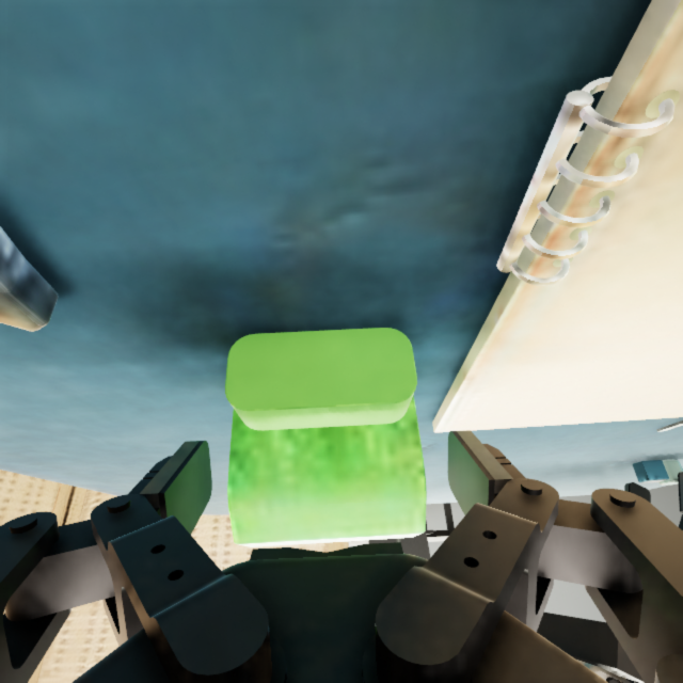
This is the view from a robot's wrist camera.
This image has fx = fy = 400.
Is the point at (539, 372) located on the left relative to the gripper in this image? (yes/no) no
Is the point at (653, 462) right of the gripper or left of it? Right for the point at (653, 462).
Where is the point at (649, 368) left-right relative to the gripper fingers, and how far? 4.9 inches right to line up with the point at (649, 368).
tcp to the point at (649, 368) along the approach axis, how far Something like 0.3 inches.
vertical offset of the point at (649, 368) from the tool axis in the gripper's own frame? Go 1.2 inches up.
